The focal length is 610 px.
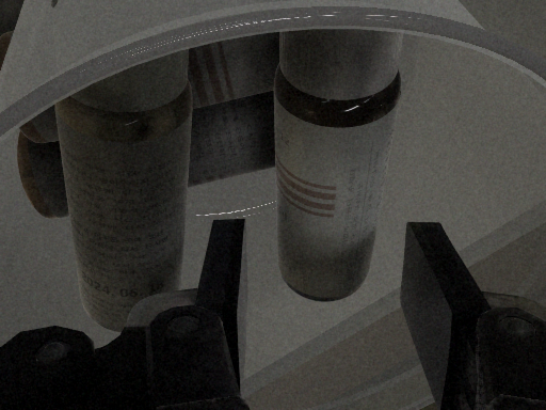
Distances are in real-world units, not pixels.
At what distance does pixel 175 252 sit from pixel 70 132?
38mm

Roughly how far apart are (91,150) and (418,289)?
69 millimetres

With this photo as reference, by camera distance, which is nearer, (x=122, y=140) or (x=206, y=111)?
(x=122, y=140)

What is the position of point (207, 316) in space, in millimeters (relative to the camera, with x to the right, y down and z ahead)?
(-10, 17, 94)

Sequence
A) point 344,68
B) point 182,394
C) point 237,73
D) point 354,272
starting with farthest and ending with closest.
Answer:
1. point 354,272
2. point 237,73
3. point 344,68
4. point 182,394

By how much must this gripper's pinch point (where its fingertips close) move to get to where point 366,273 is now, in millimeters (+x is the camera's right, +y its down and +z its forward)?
(11, 5, 11)

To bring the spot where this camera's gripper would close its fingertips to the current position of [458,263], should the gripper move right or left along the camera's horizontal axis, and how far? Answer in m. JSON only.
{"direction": "right", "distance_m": 0.024}

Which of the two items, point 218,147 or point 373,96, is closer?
point 373,96

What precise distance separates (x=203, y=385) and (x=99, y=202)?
0.146 feet

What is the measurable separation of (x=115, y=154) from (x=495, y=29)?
108 millimetres

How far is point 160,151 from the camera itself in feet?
0.342

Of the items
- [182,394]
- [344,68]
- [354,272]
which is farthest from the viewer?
[354,272]

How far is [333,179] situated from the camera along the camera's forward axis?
11.7 centimetres

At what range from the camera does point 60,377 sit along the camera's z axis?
0.082 meters

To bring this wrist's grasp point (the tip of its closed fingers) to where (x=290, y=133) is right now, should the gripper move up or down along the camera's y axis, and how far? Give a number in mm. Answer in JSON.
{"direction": "up", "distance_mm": 25}

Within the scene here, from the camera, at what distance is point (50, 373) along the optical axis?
0.268 feet

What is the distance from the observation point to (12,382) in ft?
0.263

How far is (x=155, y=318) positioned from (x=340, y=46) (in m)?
0.051

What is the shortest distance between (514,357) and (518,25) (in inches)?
4.11

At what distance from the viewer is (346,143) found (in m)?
0.110

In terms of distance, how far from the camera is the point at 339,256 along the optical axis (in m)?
0.136

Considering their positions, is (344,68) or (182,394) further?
(344,68)

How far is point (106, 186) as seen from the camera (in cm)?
10.7

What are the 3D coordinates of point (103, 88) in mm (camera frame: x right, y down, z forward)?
(-26, -18, 93)

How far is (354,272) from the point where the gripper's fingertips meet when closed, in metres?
0.010

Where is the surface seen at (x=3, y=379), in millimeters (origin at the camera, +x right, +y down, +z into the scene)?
(-36, 23, 81)

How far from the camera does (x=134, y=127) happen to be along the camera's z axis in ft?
0.323
